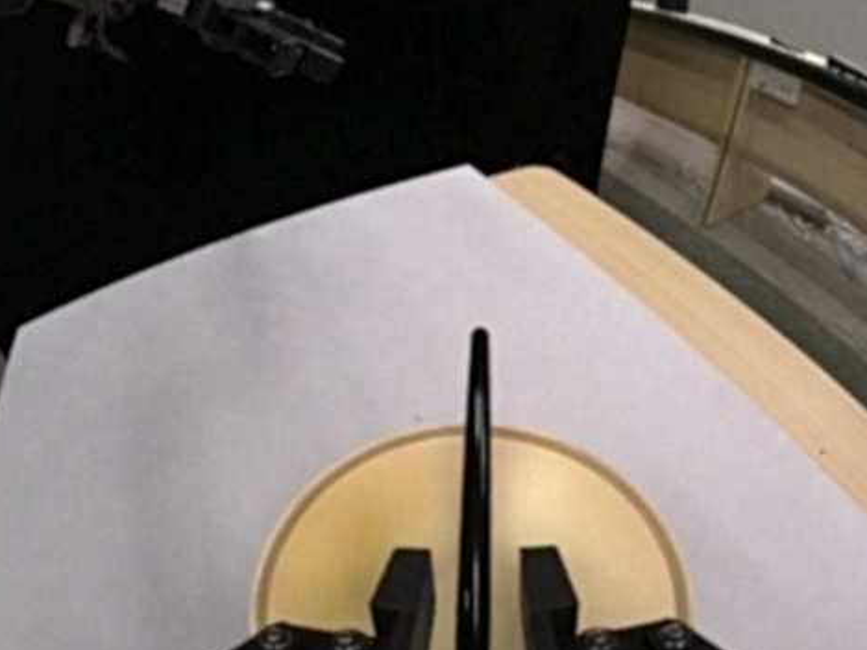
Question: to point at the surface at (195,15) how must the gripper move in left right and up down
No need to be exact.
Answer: Translate 6 in to the left and 8 in up.

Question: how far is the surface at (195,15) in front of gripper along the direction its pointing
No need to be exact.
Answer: Approx. 4 in.

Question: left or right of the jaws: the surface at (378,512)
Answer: I'm going with left.

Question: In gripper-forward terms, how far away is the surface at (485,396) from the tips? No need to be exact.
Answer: About 1 in.

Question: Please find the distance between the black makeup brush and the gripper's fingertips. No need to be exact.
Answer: 2 in away.

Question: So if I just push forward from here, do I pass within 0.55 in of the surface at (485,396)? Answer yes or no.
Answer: no

